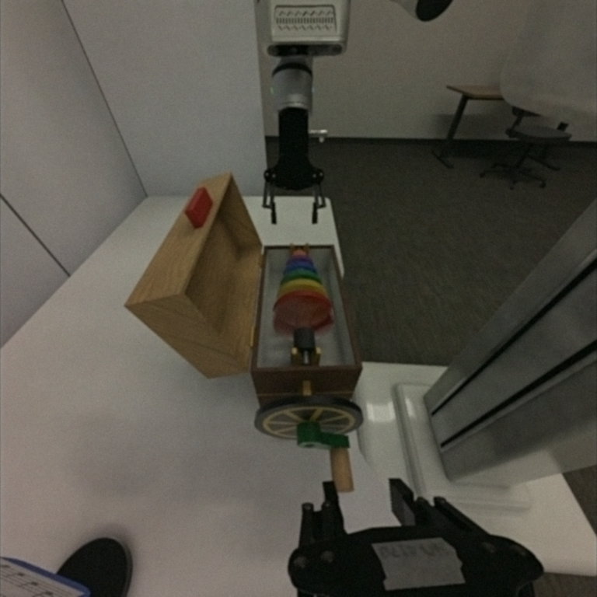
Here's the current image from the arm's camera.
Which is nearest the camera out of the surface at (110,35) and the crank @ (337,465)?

The nearer one is the crank @ (337,465).

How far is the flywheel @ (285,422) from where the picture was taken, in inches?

About 8.5 in.

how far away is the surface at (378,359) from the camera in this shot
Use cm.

Roughly 124.2 cm from the viewpoint.

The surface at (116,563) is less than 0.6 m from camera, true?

Yes

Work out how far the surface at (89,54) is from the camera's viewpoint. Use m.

Estimated at 0.596 m.

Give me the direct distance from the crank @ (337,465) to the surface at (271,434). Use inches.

Around 2.6 in, point to point.

